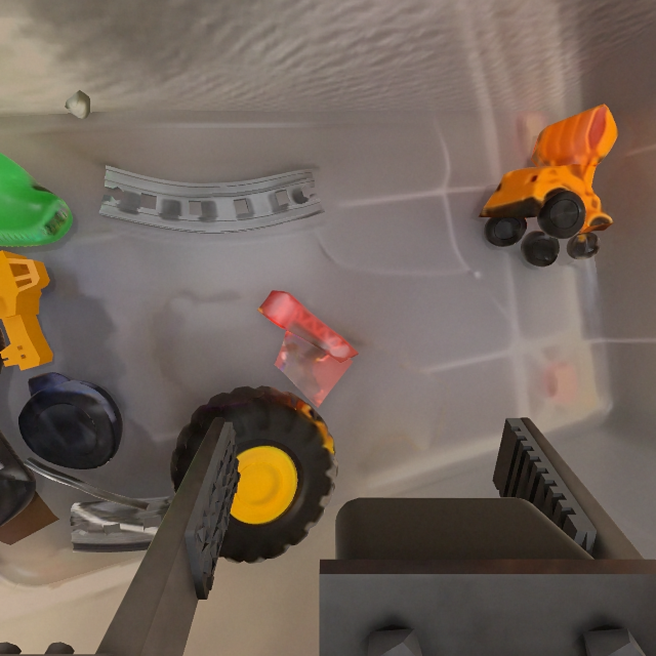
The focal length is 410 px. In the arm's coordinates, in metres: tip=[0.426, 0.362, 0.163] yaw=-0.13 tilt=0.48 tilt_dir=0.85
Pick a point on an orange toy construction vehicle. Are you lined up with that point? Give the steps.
Orange toy construction vehicle: pixel (579, 149)
Going straight down, the gripper lands at: (292, 383)
Gap right in the picture: about 0.174 m
Gap up in the picture: about 0.142 m
Picture right, in the arm's axes = (cos(yaw), sin(yaw)) = (cos(-0.13), sin(-0.13)) = (0.992, -0.130)
Picture up, in the arm's axes = (-sin(yaw), cos(yaw)) = (0.130, 0.992)
Move = gap right * picture right + gap up * picture up = 0.174 * (0.992, -0.130) + 0.142 * (0.130, 0.992) = (0.191, 0.118) m
Target = tip + move = (0.426, 0.362) + (0.191, 0.118) = (0.617, 0.480) m
Distance to move = sqrt(0.191^2 + 0.118^2) = 0.225 m
Lined up (within 0.02 m)? 0.225 >= 0.02, so no
